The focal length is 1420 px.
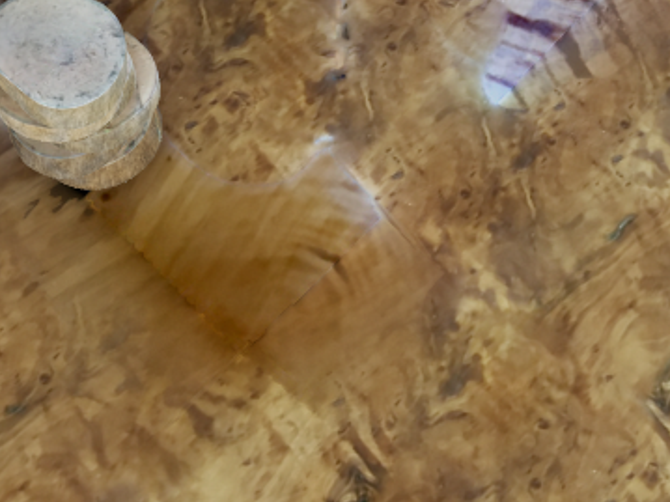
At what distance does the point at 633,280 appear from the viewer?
0.82 m

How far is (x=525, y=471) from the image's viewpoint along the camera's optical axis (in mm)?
770

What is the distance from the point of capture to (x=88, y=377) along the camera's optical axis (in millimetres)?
771

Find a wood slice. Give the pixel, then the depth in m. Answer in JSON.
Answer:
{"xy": [53, 45], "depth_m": 0.709}

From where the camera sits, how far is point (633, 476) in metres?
0.77

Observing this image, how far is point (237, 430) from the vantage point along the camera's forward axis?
766 mm

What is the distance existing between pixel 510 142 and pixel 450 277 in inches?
3.74

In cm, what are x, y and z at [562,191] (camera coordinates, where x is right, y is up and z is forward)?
(13.4, 3.5, 83.4)

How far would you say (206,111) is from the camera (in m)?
0.84

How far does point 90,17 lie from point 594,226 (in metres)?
0.32

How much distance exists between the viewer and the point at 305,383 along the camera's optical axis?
30.66 inches

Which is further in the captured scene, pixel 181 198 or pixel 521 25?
pixel 521 25

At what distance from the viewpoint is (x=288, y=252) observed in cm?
80.7

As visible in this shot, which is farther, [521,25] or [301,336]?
[521,25]

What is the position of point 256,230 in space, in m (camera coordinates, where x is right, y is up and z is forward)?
(-0.045, 0.012, 0.810)

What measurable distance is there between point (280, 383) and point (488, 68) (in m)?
0.24

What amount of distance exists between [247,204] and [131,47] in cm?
11.2

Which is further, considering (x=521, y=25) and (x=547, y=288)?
(x=521, y=25)
